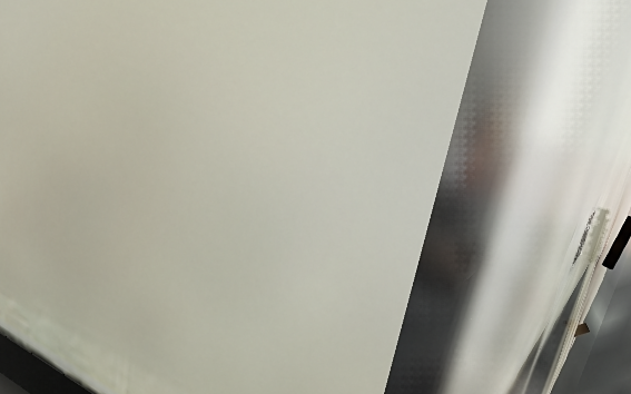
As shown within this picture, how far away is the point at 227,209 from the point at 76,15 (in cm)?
29.2

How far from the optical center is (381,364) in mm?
562

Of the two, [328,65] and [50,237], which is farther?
[50,237]

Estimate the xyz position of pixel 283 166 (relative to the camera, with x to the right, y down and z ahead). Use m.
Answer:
(-0.031, -0.030, 0.575)

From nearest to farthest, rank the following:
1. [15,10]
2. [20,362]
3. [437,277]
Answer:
1. [437,277]
2. [15,10]
3. [20,362]

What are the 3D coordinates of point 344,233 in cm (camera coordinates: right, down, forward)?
(2.7, 3.4, 55.5)

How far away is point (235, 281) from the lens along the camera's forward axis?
634 mm

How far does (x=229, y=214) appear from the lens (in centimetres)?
62.0

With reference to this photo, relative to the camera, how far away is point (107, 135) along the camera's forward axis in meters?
0.690

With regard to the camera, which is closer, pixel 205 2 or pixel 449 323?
pixel 449 323

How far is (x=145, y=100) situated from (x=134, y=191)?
10.9 cm

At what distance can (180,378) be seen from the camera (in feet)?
2.322

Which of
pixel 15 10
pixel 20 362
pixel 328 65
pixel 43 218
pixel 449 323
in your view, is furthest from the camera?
pixel 20 362

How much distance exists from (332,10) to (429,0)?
88mm

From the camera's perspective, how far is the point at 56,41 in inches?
27.68

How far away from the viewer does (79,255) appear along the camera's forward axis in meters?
0.759

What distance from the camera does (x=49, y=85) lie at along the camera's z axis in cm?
72.4

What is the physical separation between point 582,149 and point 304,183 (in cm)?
42.0

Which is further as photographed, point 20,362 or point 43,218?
point 20,362

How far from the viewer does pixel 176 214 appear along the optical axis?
659 millimetres

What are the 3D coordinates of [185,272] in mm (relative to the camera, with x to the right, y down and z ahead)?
(-148, 86, 669)

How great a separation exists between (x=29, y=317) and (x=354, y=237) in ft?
1.809

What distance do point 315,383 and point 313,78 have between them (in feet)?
1.010
